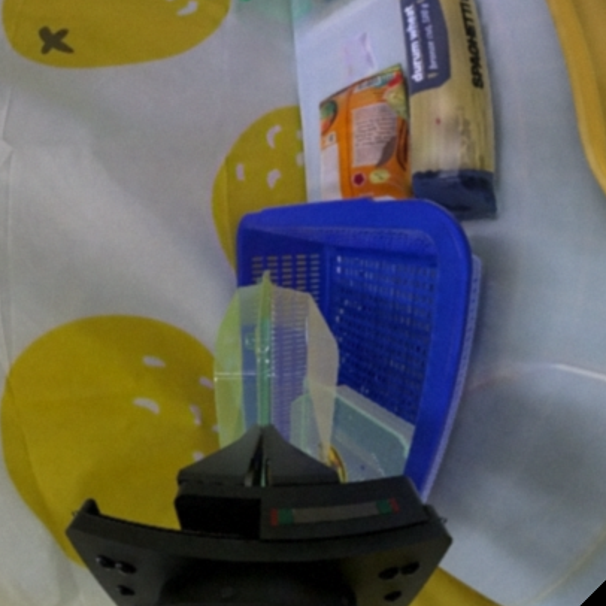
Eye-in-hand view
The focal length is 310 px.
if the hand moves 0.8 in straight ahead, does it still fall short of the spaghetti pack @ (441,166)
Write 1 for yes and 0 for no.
1
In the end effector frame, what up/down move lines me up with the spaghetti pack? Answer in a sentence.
I'd say 6.1 in up.
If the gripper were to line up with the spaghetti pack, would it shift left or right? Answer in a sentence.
The answer is right.
